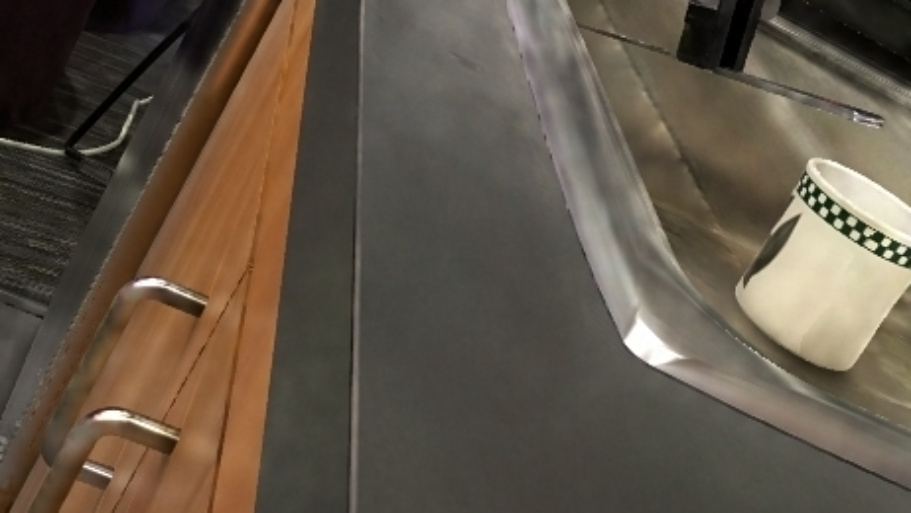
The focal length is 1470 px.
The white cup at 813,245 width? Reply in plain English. The width across the white cup at 813,245 works out to 74 mm.
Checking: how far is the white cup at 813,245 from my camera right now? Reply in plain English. From the viewpoint of this photo, the white cup at 813,245 is 754 mm away.
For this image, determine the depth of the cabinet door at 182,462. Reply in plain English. The camera sees the cabinet door at 182,462 at a depth of 514 mm.
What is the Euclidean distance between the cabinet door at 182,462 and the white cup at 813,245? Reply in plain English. The segment joining the cabinet door at 182,462 and the white cup at 813,245 has a length of 350 mm.
